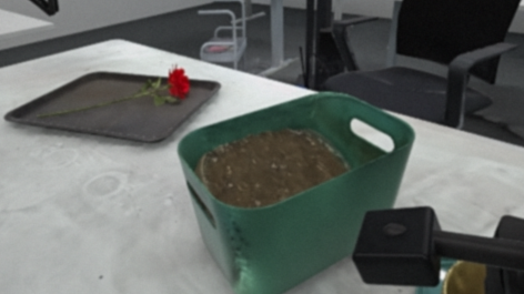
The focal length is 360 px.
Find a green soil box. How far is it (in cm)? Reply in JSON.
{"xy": [306, 234], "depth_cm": 35.3}
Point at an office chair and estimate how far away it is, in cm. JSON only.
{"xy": [473, 13], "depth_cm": 123.3}
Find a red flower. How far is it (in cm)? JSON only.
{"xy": [179, 85], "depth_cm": 85.2}
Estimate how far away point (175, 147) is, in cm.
67.1
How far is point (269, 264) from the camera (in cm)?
34.5
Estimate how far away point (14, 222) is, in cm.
50.8
